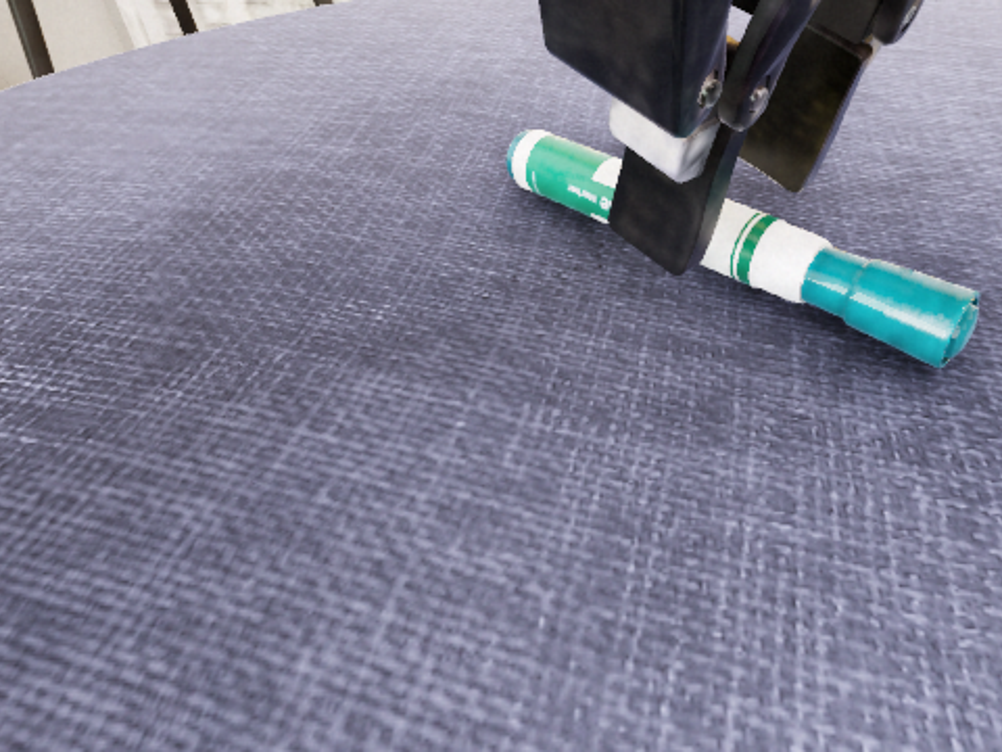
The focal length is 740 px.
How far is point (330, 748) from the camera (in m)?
0.104
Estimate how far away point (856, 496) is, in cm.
13.6
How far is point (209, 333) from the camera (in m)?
0.174
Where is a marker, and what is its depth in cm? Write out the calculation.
Pixel: (762, 239)
Edge pixels: (752, 285), (778, 219)
Apparent size = sqrt((778 - 752)^2 + (285 - 219)^2) = 71 px
Physical size: about 1.7 cm
Distance from the camera = focal length * physical size / apparent size = 740 * 1.7 / 71 = 17.7 cm
